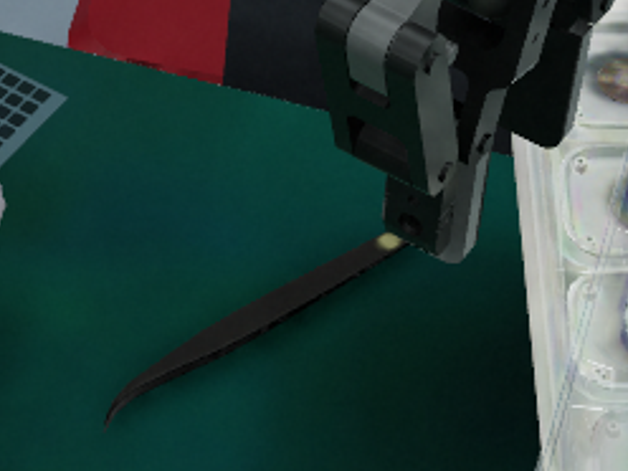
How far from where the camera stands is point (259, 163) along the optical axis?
1.083 metres

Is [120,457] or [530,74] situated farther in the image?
[120,457]

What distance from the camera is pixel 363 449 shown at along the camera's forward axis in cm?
101.1

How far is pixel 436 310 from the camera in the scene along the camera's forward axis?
1049 mm

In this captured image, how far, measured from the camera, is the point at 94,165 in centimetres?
107.6

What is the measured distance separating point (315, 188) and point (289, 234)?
0.021 metres

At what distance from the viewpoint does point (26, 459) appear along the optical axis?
0.998 metres

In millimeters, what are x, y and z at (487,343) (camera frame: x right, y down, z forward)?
(52, 32, 1042)

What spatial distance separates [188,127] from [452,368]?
0.405 feet

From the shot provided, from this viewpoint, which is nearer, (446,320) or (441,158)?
(441,158)

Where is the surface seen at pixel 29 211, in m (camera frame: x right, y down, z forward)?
(-0.088, -0.007, 1.062)

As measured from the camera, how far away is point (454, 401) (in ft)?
3.365

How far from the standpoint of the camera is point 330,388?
102.5 centimetres

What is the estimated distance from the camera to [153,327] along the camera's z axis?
3.395ft

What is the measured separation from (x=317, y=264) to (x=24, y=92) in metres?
0.114

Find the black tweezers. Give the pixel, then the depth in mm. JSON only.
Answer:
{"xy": [289, 295], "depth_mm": 1041}

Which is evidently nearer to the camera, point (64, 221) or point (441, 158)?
point (441, 158)

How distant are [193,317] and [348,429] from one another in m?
0.061
